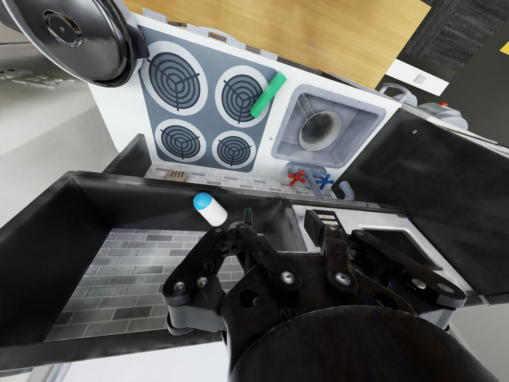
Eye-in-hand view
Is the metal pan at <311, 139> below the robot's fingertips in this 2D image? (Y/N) N
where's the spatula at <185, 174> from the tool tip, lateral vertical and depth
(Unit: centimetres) 20.9 centimetres to the left, 0.1 centimetres up and 25.3 centimetres forward
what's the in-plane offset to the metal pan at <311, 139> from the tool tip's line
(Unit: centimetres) 16.6 centimetres to the right and 9.3 centimetres up
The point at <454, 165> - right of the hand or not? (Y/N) Y
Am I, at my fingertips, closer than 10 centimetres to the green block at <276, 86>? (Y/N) N
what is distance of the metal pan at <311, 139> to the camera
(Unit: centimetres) 48.8 centimetres
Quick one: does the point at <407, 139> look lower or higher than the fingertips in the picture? higher
